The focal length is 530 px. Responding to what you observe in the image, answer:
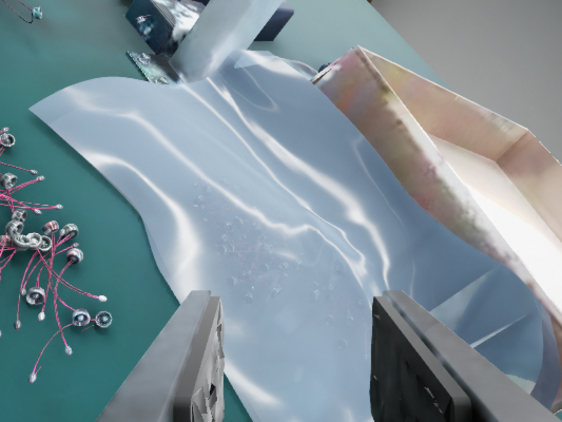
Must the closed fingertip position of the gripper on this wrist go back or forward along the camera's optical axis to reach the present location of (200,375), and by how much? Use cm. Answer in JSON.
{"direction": "back", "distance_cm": 3.6}

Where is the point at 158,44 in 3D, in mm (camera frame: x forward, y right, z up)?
(429, -100, 136)

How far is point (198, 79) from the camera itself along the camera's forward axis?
41.9cm

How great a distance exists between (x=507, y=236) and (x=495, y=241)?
220 mm

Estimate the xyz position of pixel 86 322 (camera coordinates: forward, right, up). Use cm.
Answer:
(22.0, -8.2, -4.7)

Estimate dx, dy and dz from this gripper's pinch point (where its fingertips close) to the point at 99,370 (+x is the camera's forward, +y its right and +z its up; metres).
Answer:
(0.114, -0.079, -0.039)

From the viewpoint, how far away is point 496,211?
22.31 inches

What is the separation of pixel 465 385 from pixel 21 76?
316 mm

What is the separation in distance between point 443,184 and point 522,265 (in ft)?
0.247

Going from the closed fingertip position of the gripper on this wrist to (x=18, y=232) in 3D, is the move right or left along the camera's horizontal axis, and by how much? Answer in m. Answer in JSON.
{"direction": "left", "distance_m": 0.116}

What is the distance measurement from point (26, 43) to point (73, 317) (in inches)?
7.95

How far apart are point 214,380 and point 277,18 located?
1.909 ft

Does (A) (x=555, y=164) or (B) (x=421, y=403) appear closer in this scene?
(B) (x=421, y=403)

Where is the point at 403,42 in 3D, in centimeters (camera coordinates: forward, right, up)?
(132.6, 30.5, 42.0)

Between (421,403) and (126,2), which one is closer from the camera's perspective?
(421,403)

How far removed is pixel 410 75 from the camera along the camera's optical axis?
50.5 cm

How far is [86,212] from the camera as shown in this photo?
270 millimetres

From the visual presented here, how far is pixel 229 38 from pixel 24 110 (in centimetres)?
16.9

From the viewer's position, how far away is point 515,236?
1.794 feet

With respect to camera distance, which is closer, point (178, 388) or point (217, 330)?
point (178, 388)

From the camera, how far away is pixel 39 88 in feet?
1.015

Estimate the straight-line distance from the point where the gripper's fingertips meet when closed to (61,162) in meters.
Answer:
0.222

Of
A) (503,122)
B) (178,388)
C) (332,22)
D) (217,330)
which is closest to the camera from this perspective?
(178,388)

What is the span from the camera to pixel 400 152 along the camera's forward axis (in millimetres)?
390

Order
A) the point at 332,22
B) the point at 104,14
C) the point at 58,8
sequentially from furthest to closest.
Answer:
the point at 332,22 → the point at 104,14 → the point at 58,8

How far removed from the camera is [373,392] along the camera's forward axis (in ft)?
0.329

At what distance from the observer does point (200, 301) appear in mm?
94
